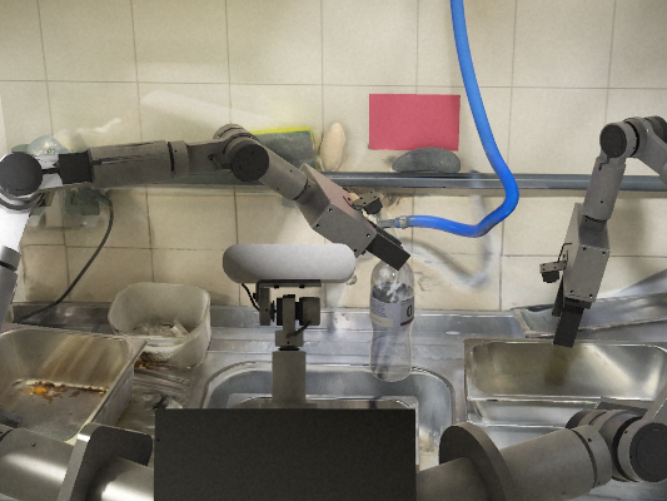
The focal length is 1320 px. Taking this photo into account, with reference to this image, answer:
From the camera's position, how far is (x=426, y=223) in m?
2.120

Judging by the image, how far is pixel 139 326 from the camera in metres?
2.376

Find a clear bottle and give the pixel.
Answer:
(383, 308)

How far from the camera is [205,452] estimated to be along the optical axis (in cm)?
144.6

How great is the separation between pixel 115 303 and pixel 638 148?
0.968 metres

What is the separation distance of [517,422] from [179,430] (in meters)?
0.679

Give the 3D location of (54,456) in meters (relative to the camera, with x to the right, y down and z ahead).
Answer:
(-0.325, 0.240, 1.536)

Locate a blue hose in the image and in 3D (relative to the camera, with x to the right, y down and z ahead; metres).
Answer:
(459, 29), at (0.192, -0.336, 2.009)

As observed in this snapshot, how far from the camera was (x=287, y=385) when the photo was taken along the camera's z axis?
1520 mm

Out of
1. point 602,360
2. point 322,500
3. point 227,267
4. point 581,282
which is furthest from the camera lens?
point 602,360

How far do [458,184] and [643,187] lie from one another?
304 millimetres

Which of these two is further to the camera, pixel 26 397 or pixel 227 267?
pixel 26 397

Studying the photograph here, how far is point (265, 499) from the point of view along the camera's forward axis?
56.61 inches

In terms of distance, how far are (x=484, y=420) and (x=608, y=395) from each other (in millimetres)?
252

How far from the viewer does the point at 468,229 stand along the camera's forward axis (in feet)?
6.688

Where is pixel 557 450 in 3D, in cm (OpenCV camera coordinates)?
(26.0, 23.2, 153.8)

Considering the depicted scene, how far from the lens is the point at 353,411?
57.03 inches

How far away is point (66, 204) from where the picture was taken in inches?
88.75

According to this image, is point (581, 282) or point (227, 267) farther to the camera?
point (581, 282)
